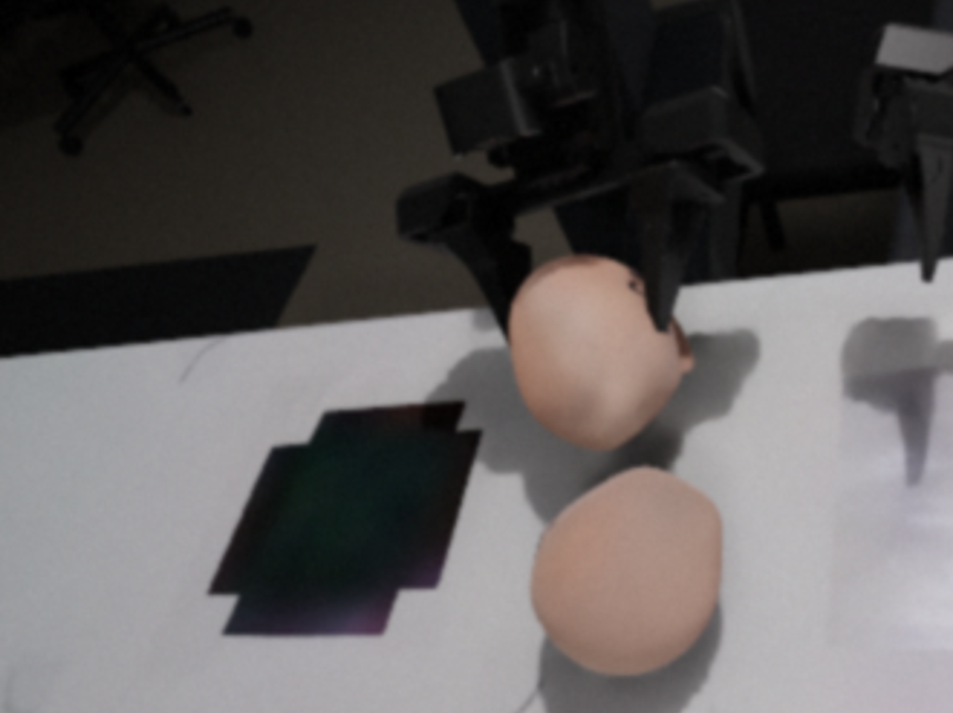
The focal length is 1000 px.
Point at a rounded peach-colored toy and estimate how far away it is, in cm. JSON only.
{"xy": [599, 356], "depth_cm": 45.3}
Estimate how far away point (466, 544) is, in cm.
53.5
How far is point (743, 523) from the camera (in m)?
0.487
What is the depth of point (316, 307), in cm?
200.1
